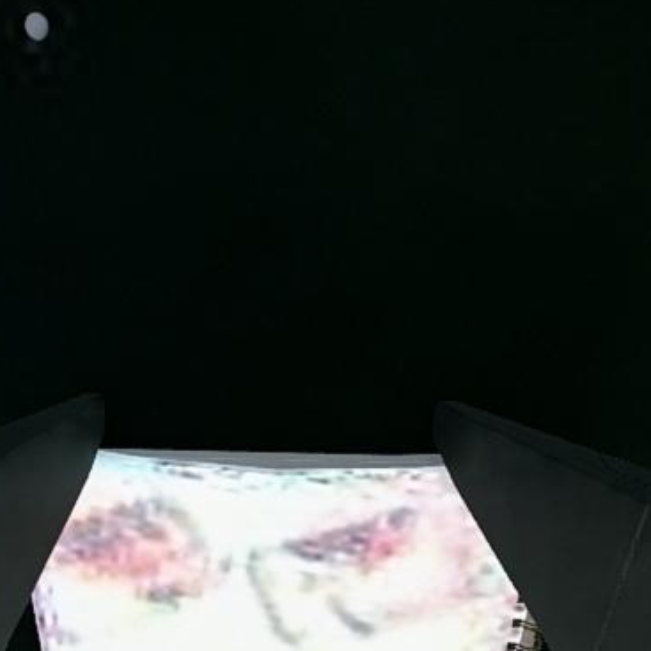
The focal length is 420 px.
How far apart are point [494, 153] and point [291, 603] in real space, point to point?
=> Roughly 128 mm
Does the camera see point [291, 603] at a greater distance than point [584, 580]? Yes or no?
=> Yes
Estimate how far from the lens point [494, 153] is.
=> Roughly 105 mm
